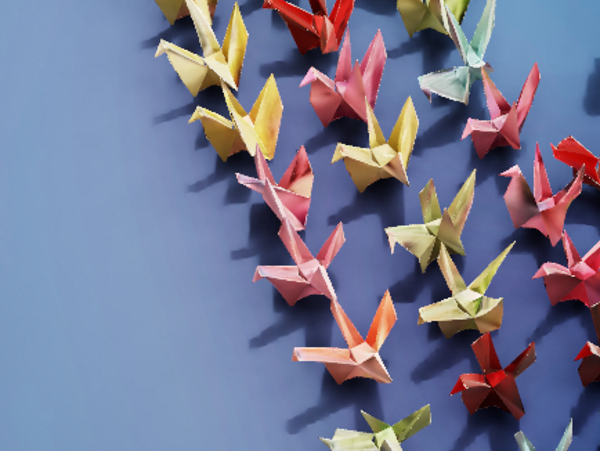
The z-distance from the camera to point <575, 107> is 89.9 centimeters.
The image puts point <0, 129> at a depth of 89.8 centimeters.
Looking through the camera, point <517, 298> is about 85.1 centimeters away.
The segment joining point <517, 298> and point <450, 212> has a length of 5.8 centimeters.
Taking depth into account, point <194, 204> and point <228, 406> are 11.0 centimeters apart.
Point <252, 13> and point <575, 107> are 17.9 centimeters apart.
